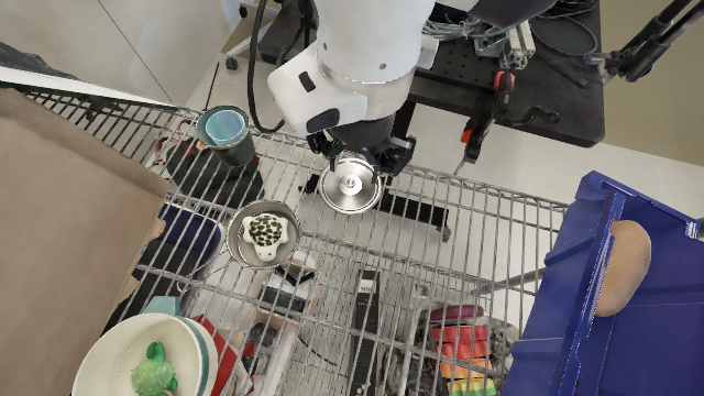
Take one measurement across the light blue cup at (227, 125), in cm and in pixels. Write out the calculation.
Real size ≈ 5.3 cm
Edge pixels: (209, 135), (243, 118)
Size in pixels = √((243 − 209)² + (135 − 118)²) = 38 px
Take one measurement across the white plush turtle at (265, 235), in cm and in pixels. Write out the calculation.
Real size ≈ 6.4 cm
Edge pixels: (265, 213), (265, 260)
Size in pixels = 260 − 213 = 47 px
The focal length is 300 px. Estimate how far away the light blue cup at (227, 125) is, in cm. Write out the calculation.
Distance = focal length × real size ÷ size in pixels = 300 × 5.3 ÷ 38 = 41.8 cm
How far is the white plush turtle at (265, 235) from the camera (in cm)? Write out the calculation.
Distance = focal length × real size ÷ size in pixels = 300 × 6.4 ÷ 47 = 40.9 cm
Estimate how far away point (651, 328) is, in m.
0.343
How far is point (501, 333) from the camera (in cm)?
88.1
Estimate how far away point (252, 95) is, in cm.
27.1
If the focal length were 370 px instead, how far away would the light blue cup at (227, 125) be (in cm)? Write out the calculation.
Distance = focal length × real size ÷ size in pixels = 370 × 5.3 ÷ 38 = 51.6 cm
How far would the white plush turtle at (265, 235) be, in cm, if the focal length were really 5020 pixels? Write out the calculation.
Distance = focal length × real size ÷ size in pixels = 5020 × 6.4 ÷ 47 = 683.6 cm
